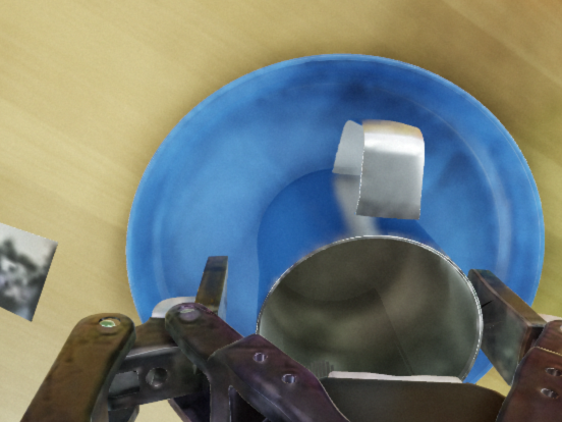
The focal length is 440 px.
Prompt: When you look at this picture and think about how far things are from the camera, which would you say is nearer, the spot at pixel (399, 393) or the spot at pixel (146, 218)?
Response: The spot at pixel (399, 393).

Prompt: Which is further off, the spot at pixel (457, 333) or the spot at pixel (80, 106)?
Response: The spot at pixel (80, 106).

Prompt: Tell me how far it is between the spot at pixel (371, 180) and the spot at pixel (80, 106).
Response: 0.139 m.

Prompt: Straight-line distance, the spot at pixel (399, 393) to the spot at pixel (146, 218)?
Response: 0.137 m.

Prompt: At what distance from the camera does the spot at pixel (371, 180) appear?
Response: 0.119 m.

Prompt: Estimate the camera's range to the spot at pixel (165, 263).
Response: 0.212 m.

